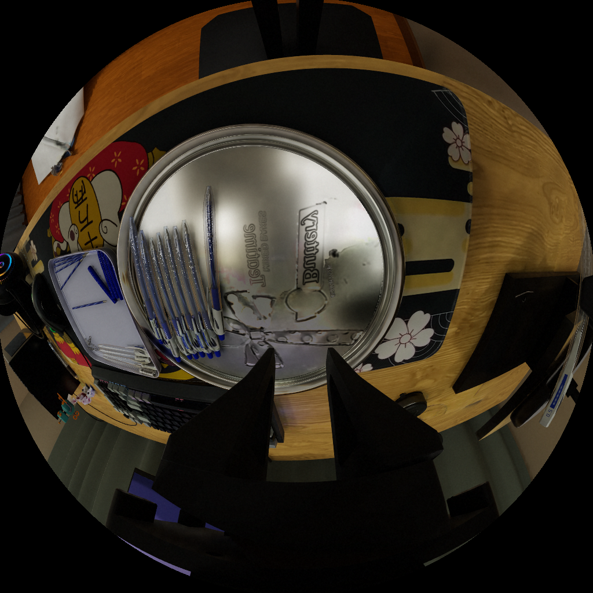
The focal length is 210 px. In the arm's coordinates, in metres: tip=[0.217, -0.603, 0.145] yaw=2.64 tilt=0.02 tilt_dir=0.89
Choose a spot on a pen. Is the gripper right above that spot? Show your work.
Pen: at (212, 283)
Where the gripper would land: (299, 296)
Gap right in the image ≈ -0.069 m
Gap up in the image ≈ 0.017 m
Image right, in the arm's axes = (cos(yaw), sin(yaw)) = (cos(2.64), sin(2.64)) = (-0.877, 0.481)
Image up, in the arm's axes = (-sin(yaw), cos(yaw)) = (-0.481, -0.877)
Move = gap right × image right + gap up × image up = -0.069 × (-0.877, 0.481) + 0.017 × (-0.481, -0.877) = (0.052, -0.048) m
Goal = tip + move = (0.217, -0.603) + (0.052, -0.048) = (0.269, -0.651) m
Length of the move = √(0.052² + (-0.048)²) = 0.071 m
Lined up (within 0.02 m)? 0.071 ≥ 0.02, so no
